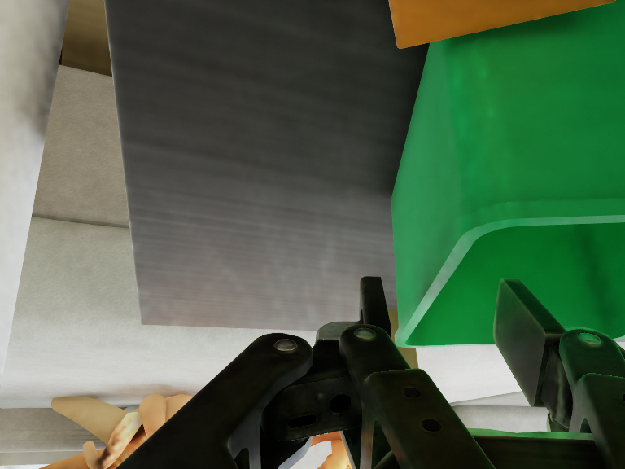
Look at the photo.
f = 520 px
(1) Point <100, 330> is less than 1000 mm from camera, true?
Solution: yes
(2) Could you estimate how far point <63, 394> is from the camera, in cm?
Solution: 86.4 cm
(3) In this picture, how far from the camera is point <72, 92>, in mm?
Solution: 642 mm
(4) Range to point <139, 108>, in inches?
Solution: 7.5 in
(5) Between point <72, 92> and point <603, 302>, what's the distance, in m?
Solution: 0.628 m
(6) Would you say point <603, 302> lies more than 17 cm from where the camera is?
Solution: yes
